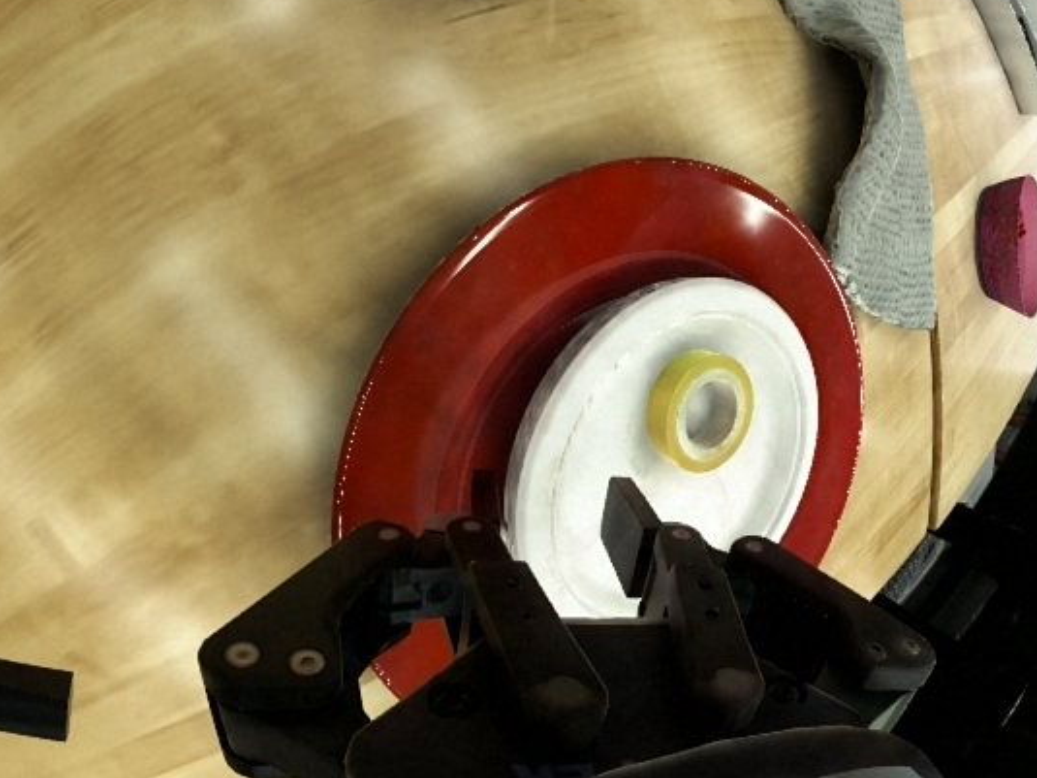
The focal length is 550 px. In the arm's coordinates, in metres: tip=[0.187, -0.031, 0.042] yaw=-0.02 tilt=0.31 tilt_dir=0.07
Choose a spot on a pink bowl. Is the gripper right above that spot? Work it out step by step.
Pink bowl: at (1016, 278)
Going straight down, the gripper lands at: (541, 496)
Error right in the image ≈ 0.393 m
Error up in the image ≈ 0.130 m
Image right, in the arm's axes = (cos(yaw), sin(yaw)) = (cos(-0.02), sin(-0.02)) = (1.000, -0.020)
Image up, in the arm's axes = (-sin(yaw), cos(yaw)) = (0.020, 1.000)
Move = error right × image right + error up × image up = 0.393 × (1.000, -0.020) + 0.130 × (0.020, 1.000) = (0.396, 0.122) m
New position = tip + move = (0.187, -0.031) + (0.396, 0.122) = (0.583, 0.091) m
Length of the move = √(0.396² + 0.122²) = 0.414 m
Lined up (within 0.02 m)? 0.414 ≥ 0.02, so no
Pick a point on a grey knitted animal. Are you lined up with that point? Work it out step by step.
Grey knitted animal: at (853, 4)
Going straight down, the gripper lands at: (541, 496)
Error right in the image ≈ 0.184 m
Error up in the image ≈ 0.251 m
Image right, in the arm's axes = (cos(yaw), sin(yaw)) = (cos(-0.02), sin(-0.02)) = (1.000, -0.020)
Image up, in the arm's axes = (-sin(yaw), cos(yaw)) = (0.020, 1.000)
Move = error right × image right + error up × image up = 0.184 × (1.000, -0.020) + 0.251 × (0.020, 1.000) = (0.189, 0.247) m
New position = tip + move = (0.187, -0.031) + (0.189, 0.247) = (0.376, 0.216) m
Length of the move = √(0.189² + 0.247²) = 0.311 m
Lined up (within 0.02 m)? 0.311 ≥ 0.02, so no
